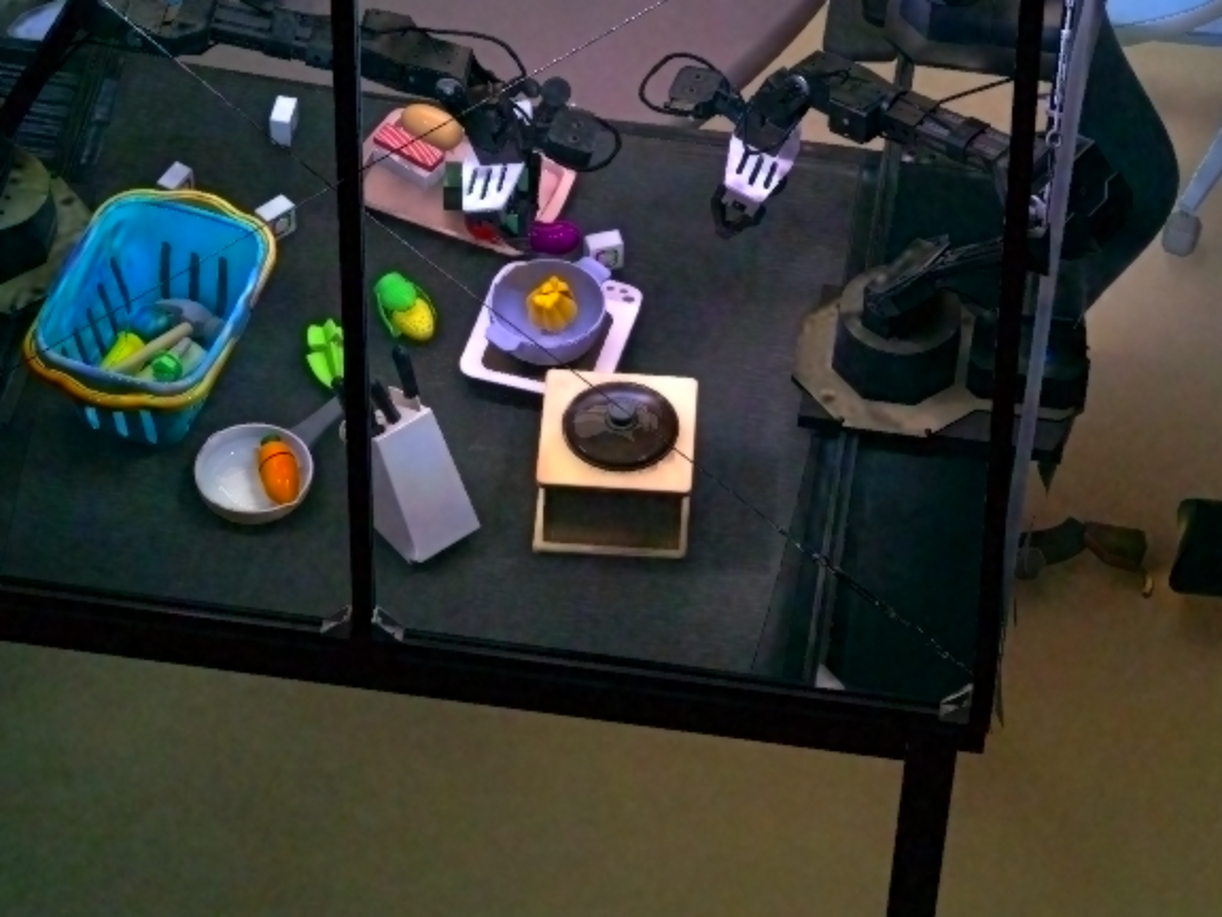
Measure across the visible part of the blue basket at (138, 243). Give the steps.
Physical span: about 26.7 cm
Edges: (84, 423), (211, 195)
Span in pixels = sqrt((211 - 84)^2 + (423 - 195)^2) = 261 px
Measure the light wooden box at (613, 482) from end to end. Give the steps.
Physical span: about 18.3 cm
Edges: (609, 558), (620, 373)
Span in pixels = sqrt((620 - 609)^2 + (558 - 373)^2) = 185 px
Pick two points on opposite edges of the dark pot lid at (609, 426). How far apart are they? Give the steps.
Physical span: about 11.3 cm
Edges: (562, 426), (678, 426)
Span in pixels = 678 - 562 = 116 px
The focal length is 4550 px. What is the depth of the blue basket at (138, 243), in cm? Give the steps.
Distance from the camera = focal length * physical span / span in pixels = 4550 * 26.7 / 261 = 465.5 cm
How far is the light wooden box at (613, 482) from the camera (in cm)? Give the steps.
Distance from the camera = focal length * physical span / span in pixels = 4550 * 18.3 / 185 = 450.1 cm
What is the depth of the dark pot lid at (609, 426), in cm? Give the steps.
Distance from the camera = focal length * physical span / span in pixels = 4550 * 11.3 / 116 = 443.2 cm
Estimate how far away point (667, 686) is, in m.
4.395
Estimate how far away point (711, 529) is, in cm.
453.4
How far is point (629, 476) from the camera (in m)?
4.427
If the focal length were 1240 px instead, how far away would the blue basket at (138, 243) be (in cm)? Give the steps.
Distance from the camera = focal length * physical span / span in pixels = 1240 * 26.7 / 261 = 126.9 cm
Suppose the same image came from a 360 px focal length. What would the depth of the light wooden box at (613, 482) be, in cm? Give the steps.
Distance from the camera = focal length * physical span / span in pixels = 360 * 18.3 / 185 = 35.6 cm
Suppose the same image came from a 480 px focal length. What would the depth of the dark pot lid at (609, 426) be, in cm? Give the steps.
Distance from the camera = focal length * physical span / span in pixels = 480 * 11.3 / 116 = 46.8 cm
